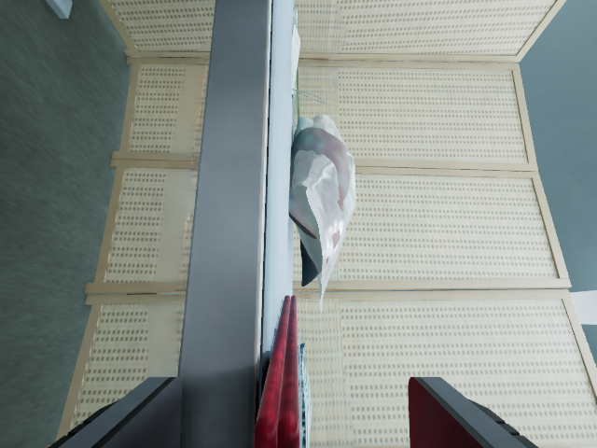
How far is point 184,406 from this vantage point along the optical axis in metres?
0.09

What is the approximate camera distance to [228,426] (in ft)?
0.28

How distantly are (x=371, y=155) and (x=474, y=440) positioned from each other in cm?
129.3

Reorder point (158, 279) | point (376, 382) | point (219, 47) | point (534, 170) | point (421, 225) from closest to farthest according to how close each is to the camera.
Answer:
point (219, 47), point (376, 382), point (158, 279), point (421, 225), point (534, 170)

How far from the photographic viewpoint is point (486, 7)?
116.8cm

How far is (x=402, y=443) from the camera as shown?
936 millimetres

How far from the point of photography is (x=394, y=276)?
1.12 m

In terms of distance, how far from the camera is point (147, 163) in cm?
123.4

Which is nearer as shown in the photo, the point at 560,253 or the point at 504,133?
the point at 560,253

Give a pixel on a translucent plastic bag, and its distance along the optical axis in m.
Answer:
(315, 194), 0.367 m

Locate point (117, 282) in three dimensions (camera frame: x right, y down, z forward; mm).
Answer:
(-640, 206, 1100)

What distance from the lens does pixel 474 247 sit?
3.821 ft

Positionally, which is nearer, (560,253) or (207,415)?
(207,415)

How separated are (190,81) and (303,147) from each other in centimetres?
111.3

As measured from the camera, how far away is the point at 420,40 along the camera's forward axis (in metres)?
1.29

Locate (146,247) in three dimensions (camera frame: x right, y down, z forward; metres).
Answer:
(-0.554, 0.087, 1.139)

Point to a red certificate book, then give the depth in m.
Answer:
(273,423), 0.060 m

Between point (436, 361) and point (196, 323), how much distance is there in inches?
44.65

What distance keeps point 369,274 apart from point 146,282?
79.1 centimetres
